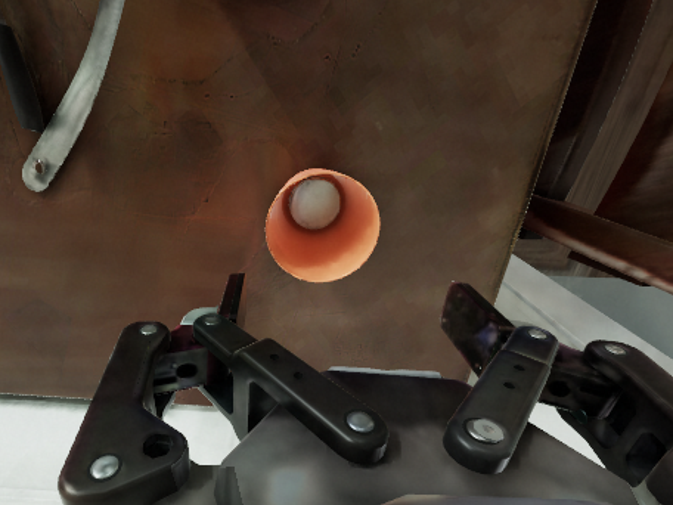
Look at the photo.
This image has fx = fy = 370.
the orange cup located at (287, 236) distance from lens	0.307 metres
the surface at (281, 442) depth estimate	0.074 metres
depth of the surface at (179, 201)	0.316 metres
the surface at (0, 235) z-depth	0.299 metres
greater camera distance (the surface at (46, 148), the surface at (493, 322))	the surface at (46, 148)
